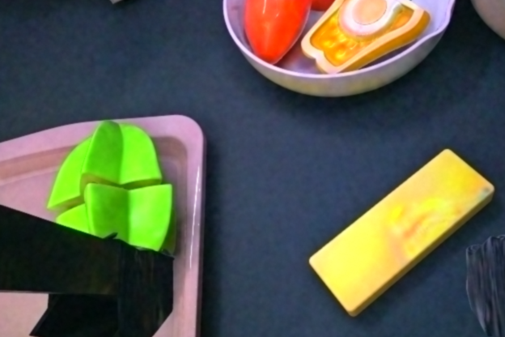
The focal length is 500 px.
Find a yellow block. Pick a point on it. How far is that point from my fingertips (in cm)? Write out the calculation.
Where the fingertips would meet: at (320, 267), depth ≈ 12.2 cm
Yellow block: at (367, 260), depth ≈ 19.7 cm
Forward = object depth − fingertip depth = 19.7 − 12.2 = 7.5 cm
Right of the fingertips ≈ 2.0 cm
Down from the fingertips ≈ 1.7 cm
Distance = √(forward² + right² + down²) = √(7.5² + 2.0² + 1.7²) = 7.9 cm
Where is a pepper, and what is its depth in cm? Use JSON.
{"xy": [380, 25], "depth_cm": 23.5}
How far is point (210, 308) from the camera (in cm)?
21.2
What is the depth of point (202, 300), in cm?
21.4
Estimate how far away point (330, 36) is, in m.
0.249
